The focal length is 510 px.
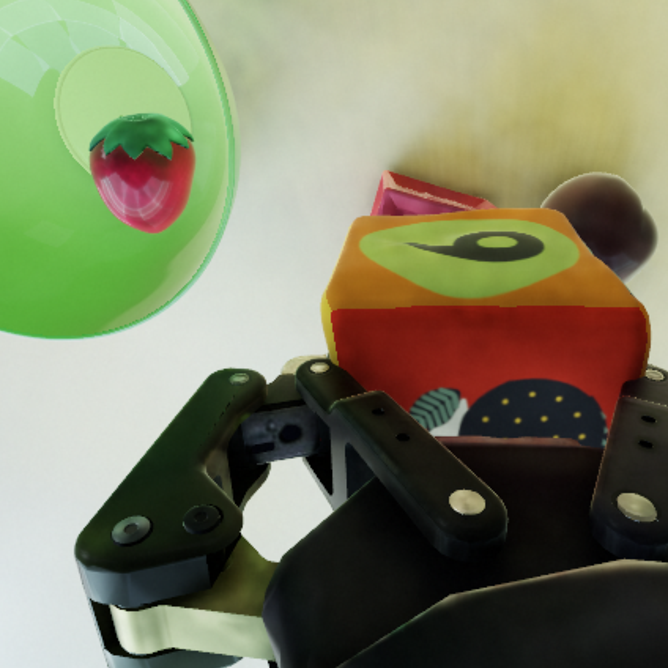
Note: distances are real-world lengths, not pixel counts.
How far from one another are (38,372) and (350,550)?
29.7cm

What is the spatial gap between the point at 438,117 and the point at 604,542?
0.680ft

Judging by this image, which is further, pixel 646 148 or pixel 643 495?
pixel 646 148

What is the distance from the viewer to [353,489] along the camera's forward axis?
10.7 centimetres

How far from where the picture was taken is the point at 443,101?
0.229m

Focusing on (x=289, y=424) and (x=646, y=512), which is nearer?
(x=646, y=512)

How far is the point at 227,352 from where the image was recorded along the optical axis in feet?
0.976

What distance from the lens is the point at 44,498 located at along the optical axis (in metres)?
0.359

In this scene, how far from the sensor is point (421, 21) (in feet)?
0.709

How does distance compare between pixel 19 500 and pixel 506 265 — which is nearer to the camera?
pixel 506 265

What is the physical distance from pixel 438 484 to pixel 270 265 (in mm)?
208

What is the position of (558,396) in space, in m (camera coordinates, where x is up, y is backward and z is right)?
(-0.015, -0.120, 0.055)

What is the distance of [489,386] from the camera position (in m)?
0.120

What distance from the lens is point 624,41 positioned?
0.688 feet

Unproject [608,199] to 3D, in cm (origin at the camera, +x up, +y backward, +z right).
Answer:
(5.5, -19.7, 11.3)

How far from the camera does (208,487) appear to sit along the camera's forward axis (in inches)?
3.45
